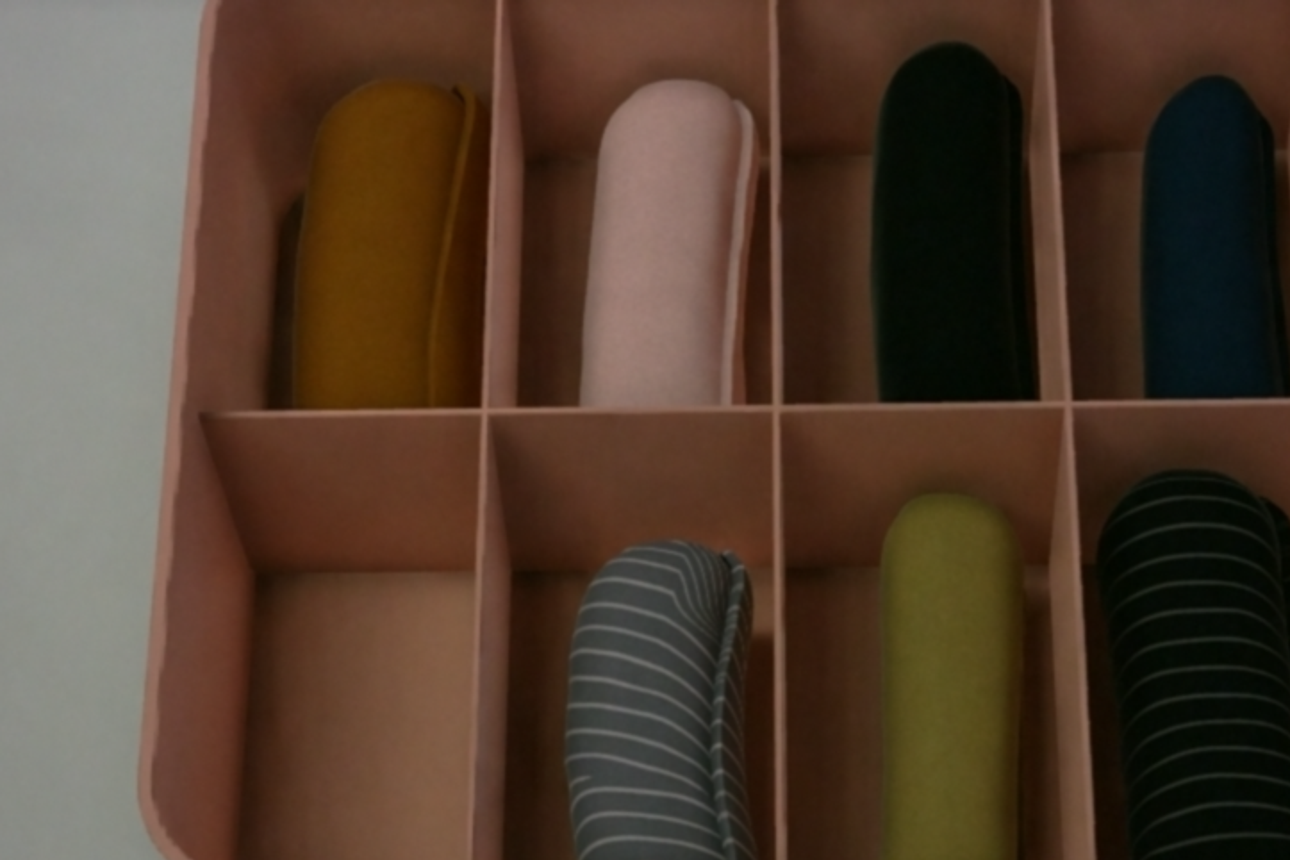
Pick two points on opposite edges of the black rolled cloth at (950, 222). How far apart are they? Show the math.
Actual size: about 3.3 cm
Endpoints: (871, 226), (1022, 219)
Size in pixels = sqrt((1022 - 871)^2 + (226 - 219)^2) = 151 px
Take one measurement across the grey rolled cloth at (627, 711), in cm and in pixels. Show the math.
Actual size: about 3.6 cm
Endpoints: (565, 714), (743, 708)
Size in pixels = sqrt((743 - 565)^2 + (714 - 708)^2) = 178 px
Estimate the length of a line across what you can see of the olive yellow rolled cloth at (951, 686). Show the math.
Actual size: about 2.9 cm
Endpoints: (881, 686), (1024, 686)
Size in pixels = 1024 - 881 = 143 px
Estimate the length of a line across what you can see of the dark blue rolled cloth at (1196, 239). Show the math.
Actual size: about 3.0 cm
Endpoints: (1140, 242), (1275, 235)
Size in pixels = sqrt((1275 - 1140)^2 + (242 - 235)^2) = 135 px
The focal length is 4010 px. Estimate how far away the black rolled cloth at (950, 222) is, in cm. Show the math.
Distance = focal length * actual size / size in pixels = 4010 * 3.3 / 151 = 87.6 cm
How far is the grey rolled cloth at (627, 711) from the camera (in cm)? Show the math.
Distance = focal length * actual size / size in pixels = 4010 * 3.6 / 178 = 81.1 cm
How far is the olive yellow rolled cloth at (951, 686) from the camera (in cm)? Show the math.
Distance = focal length * actual size / size in pixels = 4010 * 2.9 / 143 = 81.3 cm
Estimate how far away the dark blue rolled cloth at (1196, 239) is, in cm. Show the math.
Distance = focal length * actual size / size in pixels = 4010 * 3.0 / 135 = 89.1 cm
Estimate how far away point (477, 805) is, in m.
0.78
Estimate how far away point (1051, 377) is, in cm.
86.2
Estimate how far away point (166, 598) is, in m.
0.79
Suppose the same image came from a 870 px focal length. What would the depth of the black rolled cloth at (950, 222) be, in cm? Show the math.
Distance = focal length * actual size / size in pixels = 870 * 3.3 / 151 = 19.0 cm
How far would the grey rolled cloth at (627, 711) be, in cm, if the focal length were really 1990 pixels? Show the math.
Distance = focal length * actual size / size in pixels = 1990 * 3.6 / 178 = 40.2 cm
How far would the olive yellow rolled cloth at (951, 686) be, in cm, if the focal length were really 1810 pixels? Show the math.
Distance = focal length * actual size / size in pixels = 1810 * 2.9 / 143 = 36.7 cm
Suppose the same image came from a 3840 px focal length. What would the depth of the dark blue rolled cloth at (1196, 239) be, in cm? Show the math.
Distance = focal length * actual size / size in pixels = 3840 * 3.0 / 135 = 85.3 cm
